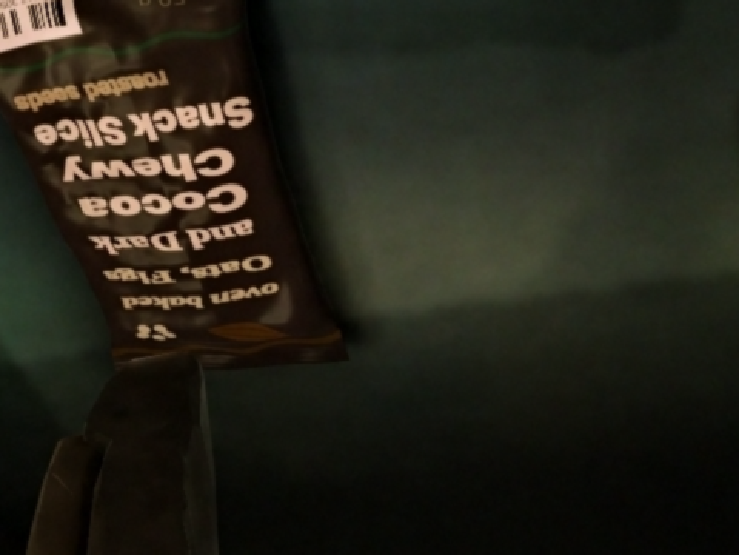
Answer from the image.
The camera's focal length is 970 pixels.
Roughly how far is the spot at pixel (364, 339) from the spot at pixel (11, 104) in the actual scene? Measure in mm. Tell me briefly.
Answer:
Close to 115 mm.
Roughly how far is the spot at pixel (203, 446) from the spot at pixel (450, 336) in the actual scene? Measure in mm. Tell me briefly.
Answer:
Close to 168 mm.
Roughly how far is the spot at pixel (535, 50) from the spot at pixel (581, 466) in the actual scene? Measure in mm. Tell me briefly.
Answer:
Close to 158 mm.
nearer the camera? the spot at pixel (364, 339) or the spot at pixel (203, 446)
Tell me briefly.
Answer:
Going with the spot at pixel (203, 446).
